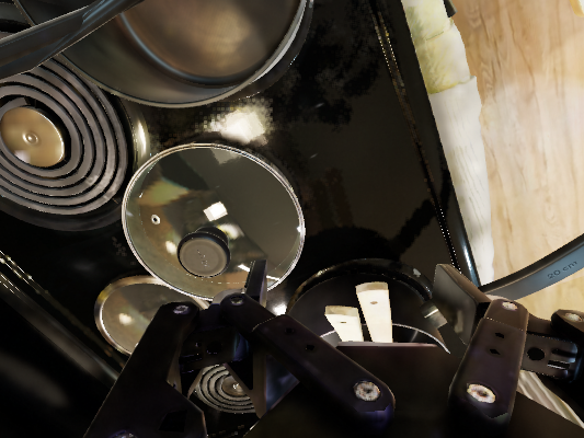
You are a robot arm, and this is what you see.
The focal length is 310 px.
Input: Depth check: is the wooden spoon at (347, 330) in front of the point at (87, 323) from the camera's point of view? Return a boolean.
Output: True
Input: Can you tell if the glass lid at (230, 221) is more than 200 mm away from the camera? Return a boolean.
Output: True
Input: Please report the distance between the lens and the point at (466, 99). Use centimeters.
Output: 36.4
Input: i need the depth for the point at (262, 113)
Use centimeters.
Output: 32.4
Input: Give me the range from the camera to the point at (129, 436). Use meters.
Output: 0.061
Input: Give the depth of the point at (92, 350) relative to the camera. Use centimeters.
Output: 48.3
